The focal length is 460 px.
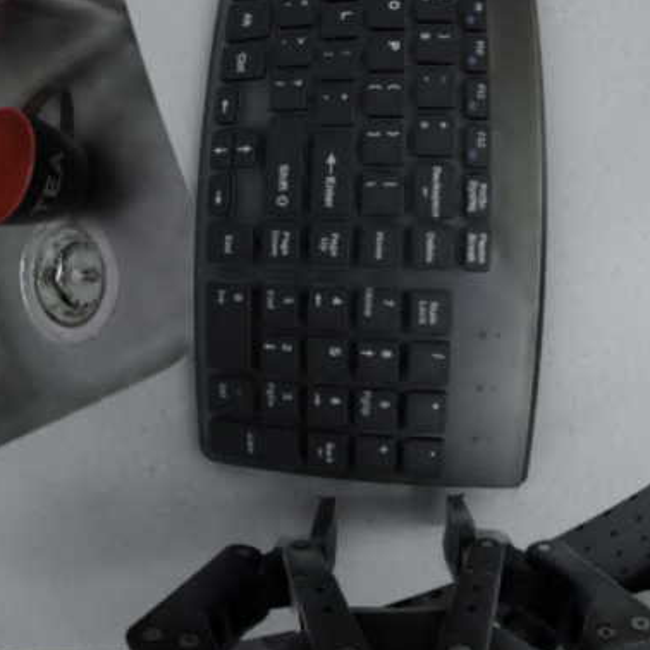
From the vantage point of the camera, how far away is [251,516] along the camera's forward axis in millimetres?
203

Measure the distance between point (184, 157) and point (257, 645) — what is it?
152.9cm

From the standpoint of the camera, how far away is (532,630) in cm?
32.5

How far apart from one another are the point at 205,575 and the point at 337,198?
0.133m

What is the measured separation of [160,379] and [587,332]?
186 millimetres

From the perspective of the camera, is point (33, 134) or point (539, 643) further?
point (539, 643)

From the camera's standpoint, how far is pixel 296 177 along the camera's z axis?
0.164 metres

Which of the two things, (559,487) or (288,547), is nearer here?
(288,547)

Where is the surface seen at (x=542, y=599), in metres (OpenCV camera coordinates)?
(0.068, 0.093, 0.123)

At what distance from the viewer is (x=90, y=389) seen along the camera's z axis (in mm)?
365

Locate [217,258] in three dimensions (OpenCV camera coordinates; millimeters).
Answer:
(-42, -25, 175)

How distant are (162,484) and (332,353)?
4.39 inches

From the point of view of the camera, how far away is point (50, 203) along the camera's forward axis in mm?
302

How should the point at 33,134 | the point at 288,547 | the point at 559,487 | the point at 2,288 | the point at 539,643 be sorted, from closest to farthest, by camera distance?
1. the point at 288,547
2. the point at 559,487
3. the point at 33,134
4. the point at 539,643
5. the point at 2,288

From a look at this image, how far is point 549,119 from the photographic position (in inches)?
6.45

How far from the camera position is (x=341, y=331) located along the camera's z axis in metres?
0.171

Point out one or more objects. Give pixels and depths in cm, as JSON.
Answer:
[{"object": "black keyboard", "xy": [403, 248], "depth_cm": 16.2}, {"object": "sink strainer", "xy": [64, 257], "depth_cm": 39.0}]

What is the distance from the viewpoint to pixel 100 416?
0.206 m
